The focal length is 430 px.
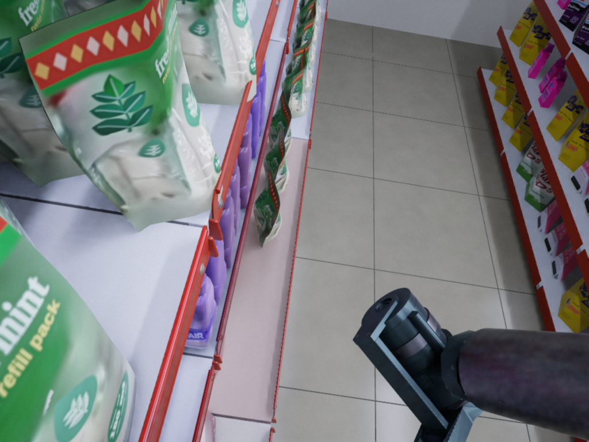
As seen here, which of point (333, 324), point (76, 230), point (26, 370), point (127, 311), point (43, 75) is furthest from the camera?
point (333, 324)

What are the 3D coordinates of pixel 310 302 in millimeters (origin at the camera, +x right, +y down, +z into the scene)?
(68, 352, 1873)

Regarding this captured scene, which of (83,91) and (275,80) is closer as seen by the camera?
(83,91)

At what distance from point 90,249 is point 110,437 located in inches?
6.40

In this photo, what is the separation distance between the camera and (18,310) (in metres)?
0.161

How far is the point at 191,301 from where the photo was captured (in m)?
0.342

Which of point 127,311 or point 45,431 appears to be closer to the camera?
point 45,431

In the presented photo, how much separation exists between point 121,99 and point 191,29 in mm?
186

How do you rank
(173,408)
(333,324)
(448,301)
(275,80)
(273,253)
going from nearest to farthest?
(173,408) → (275,80) → (273,253) → (333,324) → (448,301)

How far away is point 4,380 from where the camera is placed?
0.157 metres

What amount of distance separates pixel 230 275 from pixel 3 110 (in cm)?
43.4

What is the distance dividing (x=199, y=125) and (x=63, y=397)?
0.222m

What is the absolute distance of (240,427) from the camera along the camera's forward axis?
87.3cm

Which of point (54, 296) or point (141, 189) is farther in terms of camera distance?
point (141, 189)

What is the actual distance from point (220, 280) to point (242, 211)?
189 mm

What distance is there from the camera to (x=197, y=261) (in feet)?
1.065

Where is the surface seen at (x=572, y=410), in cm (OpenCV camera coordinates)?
(16.6, 11.3, 25.8)

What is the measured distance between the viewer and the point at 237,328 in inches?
39.36

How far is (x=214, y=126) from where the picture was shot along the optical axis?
456 mm

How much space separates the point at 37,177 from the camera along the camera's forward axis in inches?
14.63

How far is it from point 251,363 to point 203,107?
65.1cm

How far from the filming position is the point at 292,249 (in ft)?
3.782

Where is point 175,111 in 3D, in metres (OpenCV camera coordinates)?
(-0.084, -0.077, 0.304)
